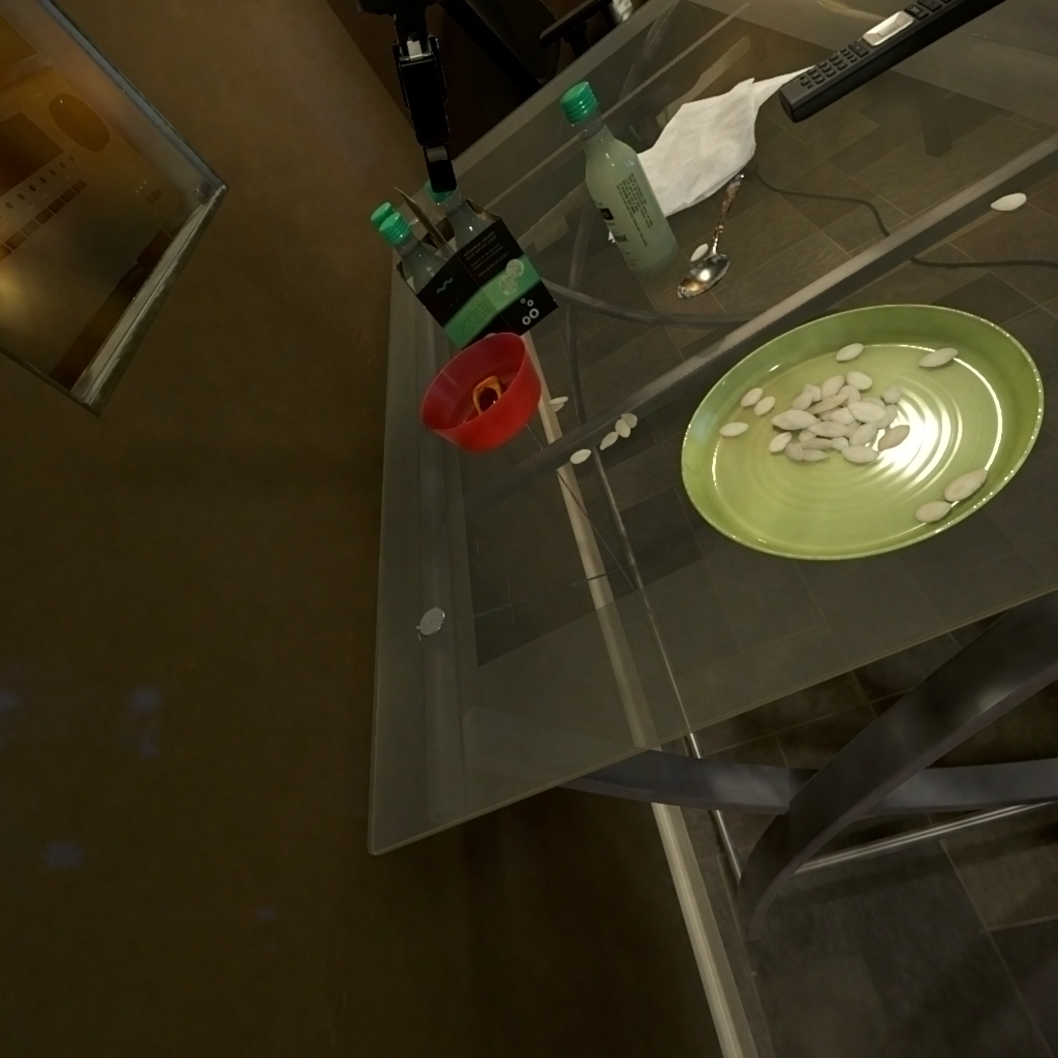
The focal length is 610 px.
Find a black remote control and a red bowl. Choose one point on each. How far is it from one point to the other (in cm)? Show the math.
Black remote control: at (896, 48), depth ≈ 53.5 cm
Red bowl: at (501, 349), depth ≈ 59.8 cm
Difference in the image plane ≈ 42.8 cm
Depth difference = 59.8 - 53.5 = 6.3 cm
Distance = sqrt(difference in the image plane^2 + depth difference^2) = sqrt(42.8^2 + 6.3^2) = 43.3 cm
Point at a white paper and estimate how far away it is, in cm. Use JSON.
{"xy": [693, 141], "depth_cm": 66.5}
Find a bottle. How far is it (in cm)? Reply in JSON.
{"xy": [463, 218], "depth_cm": 58.2}
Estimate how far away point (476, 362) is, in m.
0.61
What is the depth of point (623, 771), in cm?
50.8
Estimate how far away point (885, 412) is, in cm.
35.5
